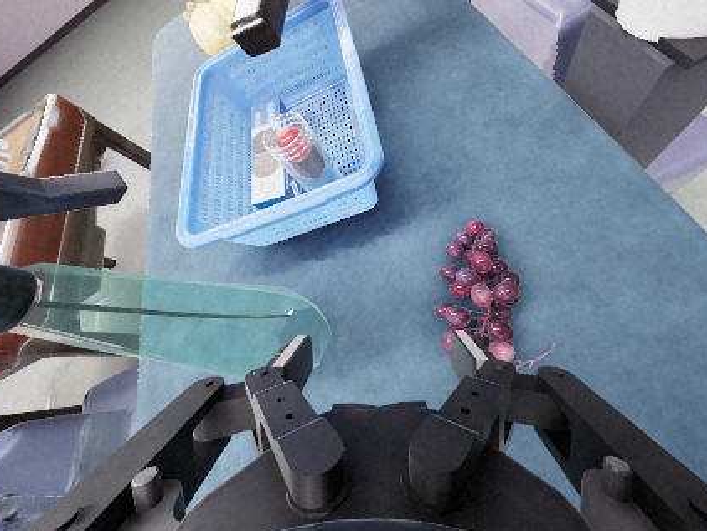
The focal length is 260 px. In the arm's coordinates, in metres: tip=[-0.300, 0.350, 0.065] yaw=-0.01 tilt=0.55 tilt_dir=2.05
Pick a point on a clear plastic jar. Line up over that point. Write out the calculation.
Clear plastic jar: at (294, 156)
Spot straight below the gripper: (419, 350)
Gap right in the picture ≈ -0.103 m
Gap up in the picture ≈ 0.204 m
Picture right, in the arm's axes = (cos(yaw), sin(yaw)) = (cos(-0.01), sin(-0.01)) = (1.000, -0.010)
Picture up, in the arm's axes = (-sin(yaw), cos(yaw)) = (0.010, 1.000)
Move = gap right * picture right + gap up * picture up = -0.103 * (1.000, -0.010) + 0.204 * (0.010, 1.000) = (-0.101, 0.205) m
Target = tip + move = (-0.300, 0.350) + (-0.101, 0.205) = (-0.401, 0.555) m
Length of the move = sqrt((-0.101)^2 + 0.205^2) = 0.229 m
Lined up to begin with (within 0.02 m)? 0.229 >= 0.02, so no
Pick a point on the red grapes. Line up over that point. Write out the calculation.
Red grapes: at (505, 277)
Spot straight below the gripper: (419, 350)
Gap right in the picture ≈ 0.093 m
Gap up in the picture ≈ 0.063 m
Picture right, in the arm's axes = (cos(yaw), sin(yaw)) = (cos(-0.01), sin(-0.01)) = (1.000, -0.010)
Picture up, in the arm's axes = (-sin(yaw), cos(yaw)) = (0.010, 1.000)
Move = gap right * picture right + gap up * picture up = 0.093 * (1.000, -0.010) + 0.063 * (0.010, 1.000) = (0.094, 0.062) m
Target = tip + move = (-0.300, 0.350) + (0.094, 0.062) = (-0.206, 0.412) m
Length of the move = sqrt(0.094^2 + 0.062^2) = 0.113 m
Lined up to begin with (within 0.02 m)? 0.113 >= 0.02, so no
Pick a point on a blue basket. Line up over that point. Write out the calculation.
Blue basket: at (350, 71)
Spot straight below the gripper: (419, 350)
Gap right in the picture ≈ -0.037 m
Gap up in the picture ≈ 0.310 m
Picture right, in the arm's axes = (cos(yaw), sin(yaw)) = (cos(-0.01), sin(-0.01)) = (1.000, -0.010)
Picture up, in the arm's axes = (-sin(yaw), cos(yaw)) = (0.010, 1.000)
Move = gap right * picture right + gap up * picture up = -0.037 * (1.000, -0.010) + 0.310 * (0.010, 1.000) = (-0.034, 0.310) m
Target = tip + move = (-0.300, 0.350) + (-0.034, 0.310) = (-0.334, 0.660) m
Length of the move = sqrt((-0.034)^2 + 0.310^2) = 0.312 m
Lined up to begin with (within 0.02 m)? 0.312 >= 0.02, so no
